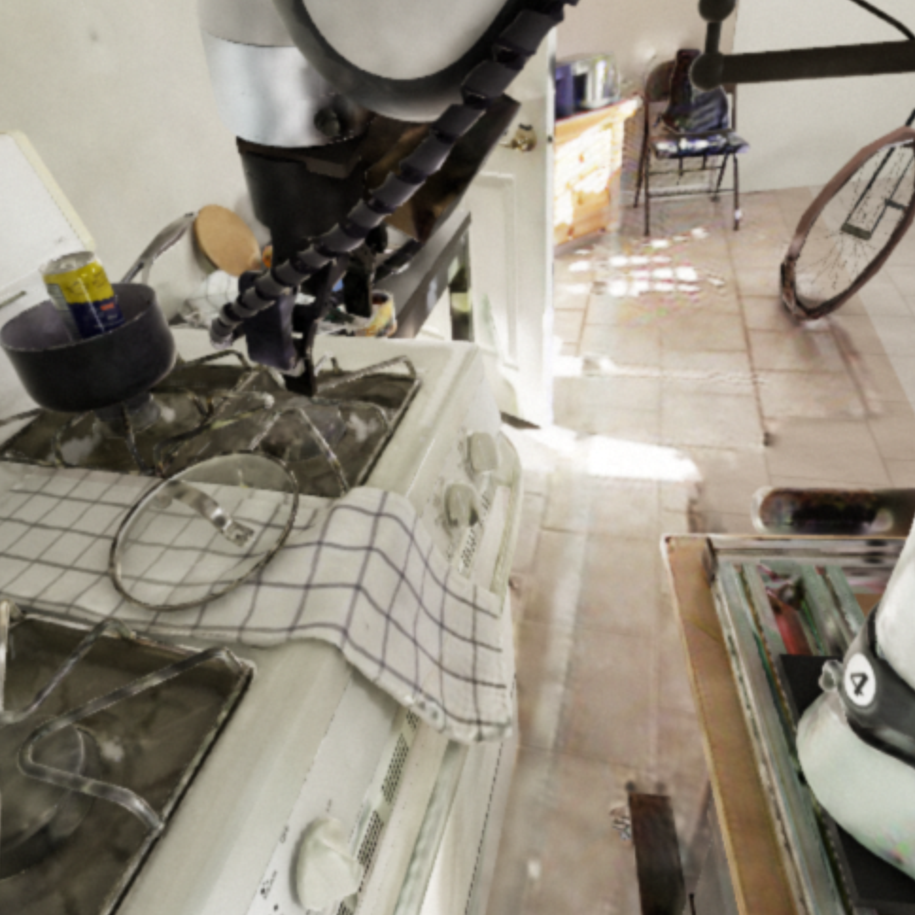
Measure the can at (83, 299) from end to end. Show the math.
True size: about 8.8 cm
Edges: (64, 255), (98, 334)
Size in pixels = sqrt((98 - 64)^2 + (334 - 255)^2) = 86 px
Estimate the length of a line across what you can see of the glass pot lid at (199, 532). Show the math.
True size: about 16.5 cm
Edges: (115, 589), (290, 472)
Size in pixels = sqrt((290 - 115)^2 + (589 - 472)^2) = 211 px
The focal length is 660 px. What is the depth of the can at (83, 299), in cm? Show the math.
Depth = focal length * true size / size in pixels = 660 * 8.8 / 86 = 67.5 cm
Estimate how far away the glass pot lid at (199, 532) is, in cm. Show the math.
Depth = focal length * true size / size in pixels = 660 * 16.5 / 211 = 51.6 cm
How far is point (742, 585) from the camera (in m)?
0.652
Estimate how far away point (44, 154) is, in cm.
108.6
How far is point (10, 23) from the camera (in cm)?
101.2
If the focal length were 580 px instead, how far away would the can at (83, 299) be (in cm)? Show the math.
Depth = focal length * true size / size in pixels = 580 * 8.8 / 86 = 59.3 cm
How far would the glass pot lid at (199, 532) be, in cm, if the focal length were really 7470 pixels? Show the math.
Depth = focal length * true size / size in pixels = 7470 * 16.5 / 211 = 584.1 cm
